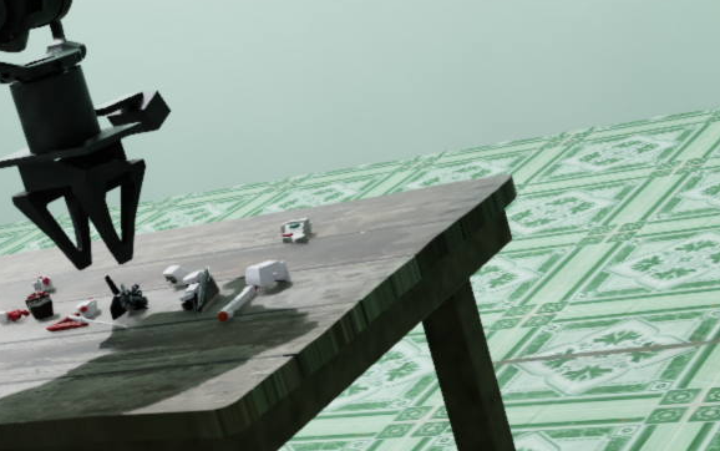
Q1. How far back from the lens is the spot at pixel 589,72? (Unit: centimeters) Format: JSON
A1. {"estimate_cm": 289}

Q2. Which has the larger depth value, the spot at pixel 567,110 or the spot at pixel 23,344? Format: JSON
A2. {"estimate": "spot at pixel 567,110"}

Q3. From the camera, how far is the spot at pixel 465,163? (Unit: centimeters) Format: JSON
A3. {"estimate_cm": 292}

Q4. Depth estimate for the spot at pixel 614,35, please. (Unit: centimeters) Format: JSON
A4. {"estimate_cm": 285}

